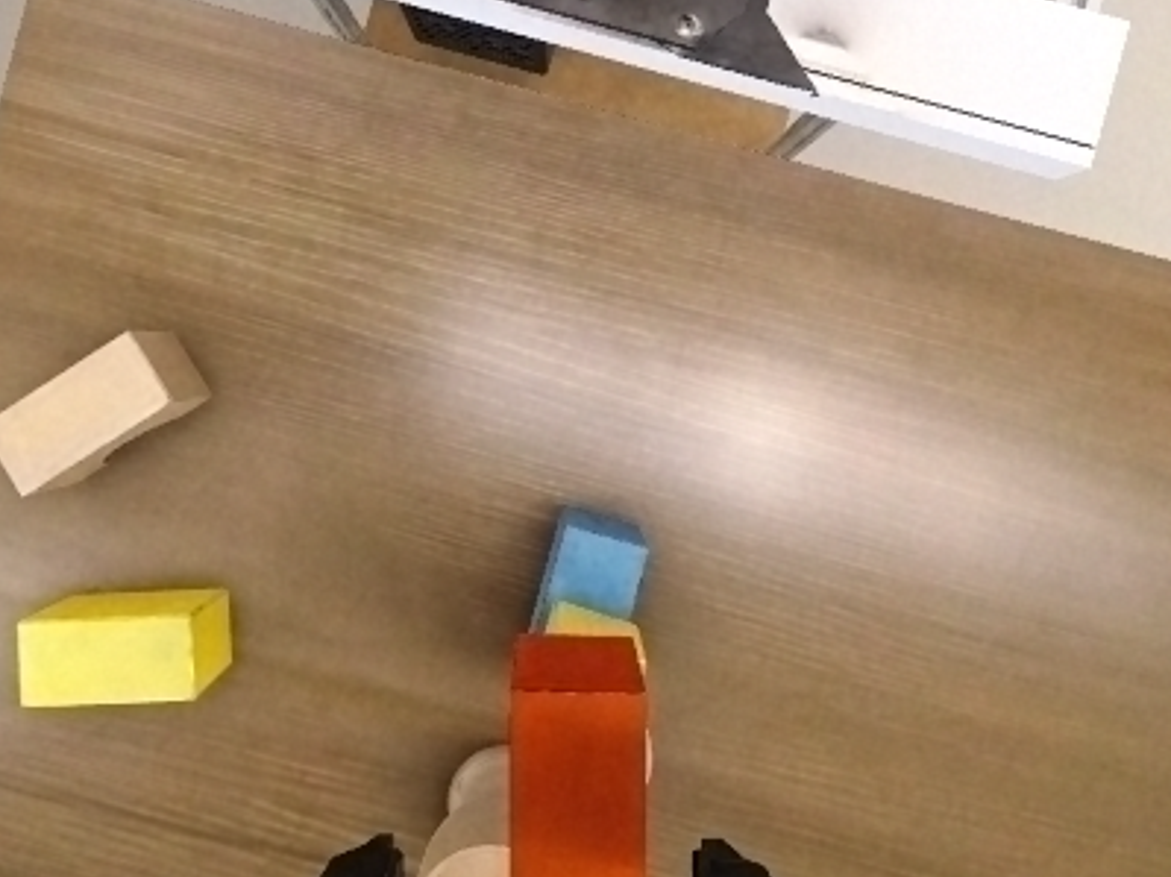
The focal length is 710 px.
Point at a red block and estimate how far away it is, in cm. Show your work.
Pixel: (579, 802)
Edges: (510, 805), (644, 805)
Apparent size = 644 - 510 = 134 px
Physical size ~ 2.8 cm
Distance = focal length * physical size / apparent size = 710 * 2.8 / 134 = 14.8 cm
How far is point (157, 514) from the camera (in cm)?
27.1
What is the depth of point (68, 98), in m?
0.272
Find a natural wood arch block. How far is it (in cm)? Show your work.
Pixel: (130, 403)
Edges: (68, 370), (117, 445)
Apparent size = sqrt((117 - 68)**2 + (445 - 370)**2) = 90 px
Physical size ~ 3.0 cm
Distance = focal length * physical size / apparent size = 710 * 3.0 / 90 = 23.7 cm
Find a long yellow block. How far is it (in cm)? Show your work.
Pixel: (54, 655)
Edges: (121, 593), (126, 703)
Apparent size = sqrt((126 - 121)**2 + (703 - 593)**2) = 110 px
Physical size ~ 3.9 cm
Distance = focal length * physical size / apparent size = 710 * 3.9 / 110 = 25.2 cm
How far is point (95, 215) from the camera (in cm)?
27.2
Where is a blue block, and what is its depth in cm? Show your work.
Pixel: (614, 561)
Edges: (546, 568), (636, 592)
Apparent size = sqrt((636 - 546)**2 + (592 - 568)**2) = 93 px
Physical size ~ 3.2 cm
Distance = focal length * physical size / apparent size = 710 * 3.2 / 93 = 24.4 cm
